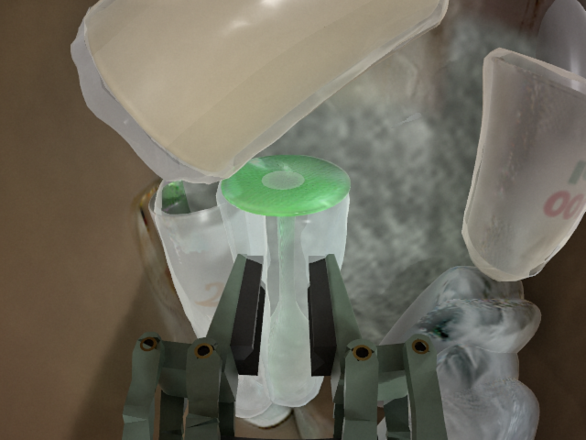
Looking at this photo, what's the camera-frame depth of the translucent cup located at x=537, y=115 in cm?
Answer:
8.2 cm
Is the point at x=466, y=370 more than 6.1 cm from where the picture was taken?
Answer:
Yes
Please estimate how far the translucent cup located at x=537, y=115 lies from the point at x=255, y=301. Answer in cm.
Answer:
13.6 cm
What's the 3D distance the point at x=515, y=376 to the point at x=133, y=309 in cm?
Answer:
23.9 cm
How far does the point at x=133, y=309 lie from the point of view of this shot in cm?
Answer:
12.4 cm
